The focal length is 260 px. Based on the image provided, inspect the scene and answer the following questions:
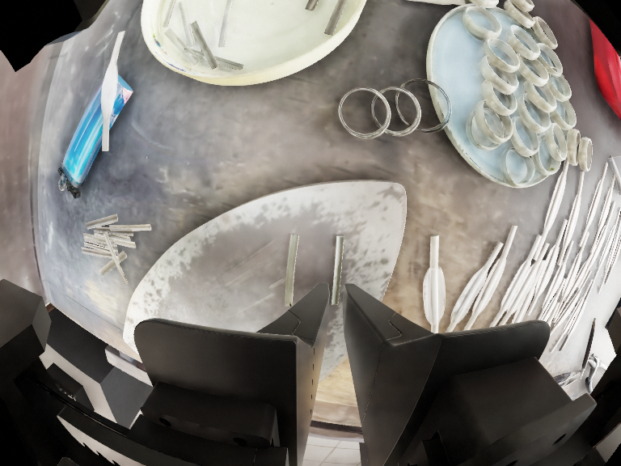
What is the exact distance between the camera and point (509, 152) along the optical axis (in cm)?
9.8

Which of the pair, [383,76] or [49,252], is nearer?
[383,76]

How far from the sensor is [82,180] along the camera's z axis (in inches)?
4.26

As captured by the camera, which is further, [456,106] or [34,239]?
[34,239]

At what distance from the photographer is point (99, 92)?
0.294 ft

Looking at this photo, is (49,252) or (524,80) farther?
(49,252)

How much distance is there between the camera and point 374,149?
105 millimetres

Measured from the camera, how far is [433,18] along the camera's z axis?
0.276 ft

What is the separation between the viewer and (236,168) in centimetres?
11.0

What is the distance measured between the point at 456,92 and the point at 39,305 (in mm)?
155

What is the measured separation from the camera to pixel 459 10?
79 mm

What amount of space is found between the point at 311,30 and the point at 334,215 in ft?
0.272

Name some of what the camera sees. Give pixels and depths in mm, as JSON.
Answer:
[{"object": "blue container", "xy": [76, 160], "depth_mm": 100}, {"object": "pale grey strip", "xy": [225, 19], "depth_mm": 86}, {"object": "round shallow container", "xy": [280, 36], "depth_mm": 89}, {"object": "off-white ring", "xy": [550, 135], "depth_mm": 85}, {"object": "slender white strip", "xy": [568, 227], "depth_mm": 107}]

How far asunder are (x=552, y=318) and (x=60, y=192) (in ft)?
1.200

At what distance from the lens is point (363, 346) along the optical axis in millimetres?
70

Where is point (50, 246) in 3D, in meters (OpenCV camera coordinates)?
(-0.204, 0.010, 0.129)

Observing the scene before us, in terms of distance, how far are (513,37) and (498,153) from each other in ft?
0.208

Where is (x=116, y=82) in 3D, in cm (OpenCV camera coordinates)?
(-9.6, -7.4, 8.7)
